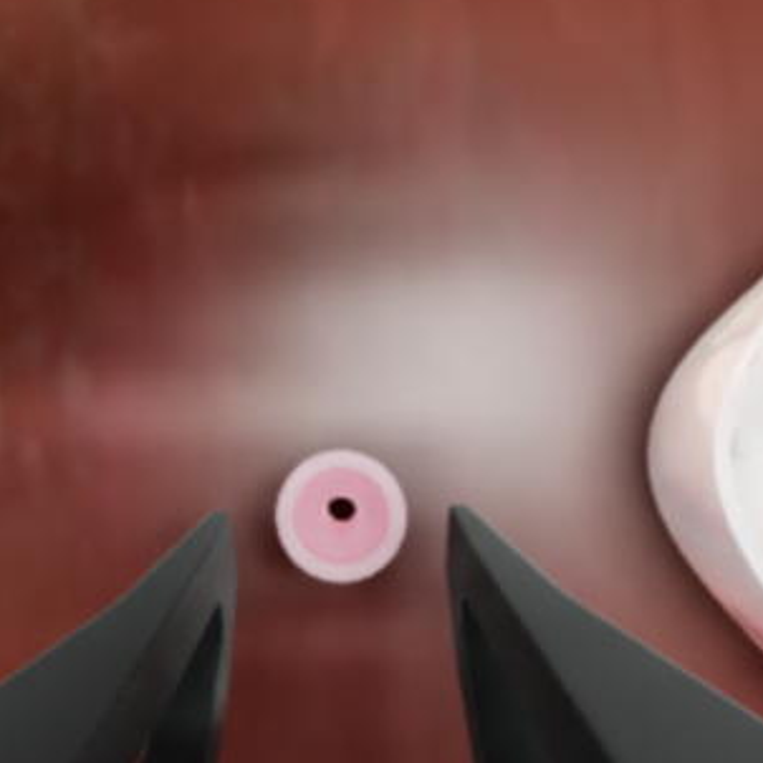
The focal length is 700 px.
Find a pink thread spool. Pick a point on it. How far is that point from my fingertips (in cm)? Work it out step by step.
Where the fingertips would meet: at (340, 537), depth ≈ 11.6 cm
Pink thread spool: at (354, 539), depth ≈ 12.6 cm
Forward = object depth - fingertip depth = 12.6 - 11.6 = 1.0 cm
Right of the fingertips ≈ 0.3 cm
Down from the fingertips ≈ 0.2 cm
Total distance = √(forward² + right² + down²) = √(1.0² + 0.3² + 0.2²) = 1.1 cm
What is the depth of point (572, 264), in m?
0.152
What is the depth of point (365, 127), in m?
0.158
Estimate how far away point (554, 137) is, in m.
0.155
